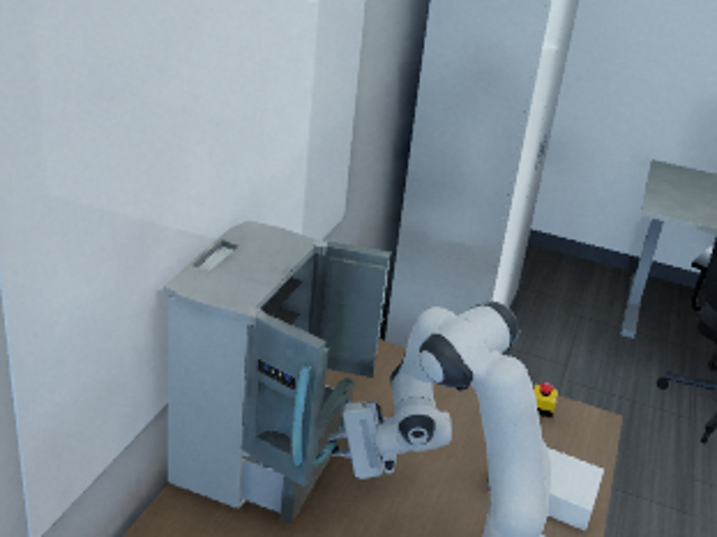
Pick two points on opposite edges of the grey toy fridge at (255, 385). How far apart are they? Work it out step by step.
Physical size ≈ 67.0 cm
Endpoints: (229, 504), (291, 230)
Size in the image = √((291 − 229)² + (504 − 230)²) = 281 px
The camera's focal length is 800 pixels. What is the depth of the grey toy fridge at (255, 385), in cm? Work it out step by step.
Distance = focal length × physical size ÷ size in the image = 800 × 67.0 ÷ 281 = 190.7 cm
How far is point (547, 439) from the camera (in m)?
2.282
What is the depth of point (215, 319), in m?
1.716
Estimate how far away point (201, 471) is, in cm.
191.0
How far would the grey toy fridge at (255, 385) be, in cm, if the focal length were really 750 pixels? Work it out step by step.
Distance = focal length × physical size ÷ size in the image = 750 × 67.0 ÷ 281 = 178.8 cm
